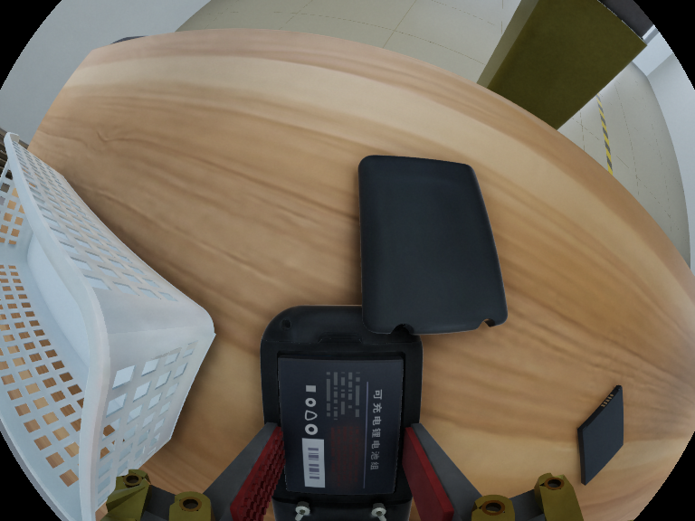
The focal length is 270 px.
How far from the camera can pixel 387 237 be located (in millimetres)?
108

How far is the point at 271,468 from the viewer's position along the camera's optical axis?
0.075m

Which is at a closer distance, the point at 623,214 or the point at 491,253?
the point at 491,253

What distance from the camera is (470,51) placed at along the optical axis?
1033 millimetres

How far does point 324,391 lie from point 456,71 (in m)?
1.443

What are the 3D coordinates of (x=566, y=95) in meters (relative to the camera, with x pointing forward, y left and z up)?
(0.234, -0.311, 0.234)

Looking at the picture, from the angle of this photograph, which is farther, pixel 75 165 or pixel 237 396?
pixel 75 165

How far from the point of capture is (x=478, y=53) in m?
1.032

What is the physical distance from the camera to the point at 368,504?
0.302 ft

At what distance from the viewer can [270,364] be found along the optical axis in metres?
0.105

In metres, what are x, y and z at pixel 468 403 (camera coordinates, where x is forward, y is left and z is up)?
(0.117, -0.064, -0.076)

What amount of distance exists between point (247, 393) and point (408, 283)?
0.097 meters

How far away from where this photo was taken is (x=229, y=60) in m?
0.150

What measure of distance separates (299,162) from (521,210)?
0.131 m

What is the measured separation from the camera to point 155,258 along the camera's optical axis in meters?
0.128

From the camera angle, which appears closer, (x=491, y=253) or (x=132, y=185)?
(x=491, y=253)

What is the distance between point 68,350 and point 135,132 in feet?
0.564

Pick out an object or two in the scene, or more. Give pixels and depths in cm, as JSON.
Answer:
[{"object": "white plastic basket", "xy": [138, 351], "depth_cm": 5.7}, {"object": "black battery cover", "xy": [405, 201], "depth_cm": 11.5}]
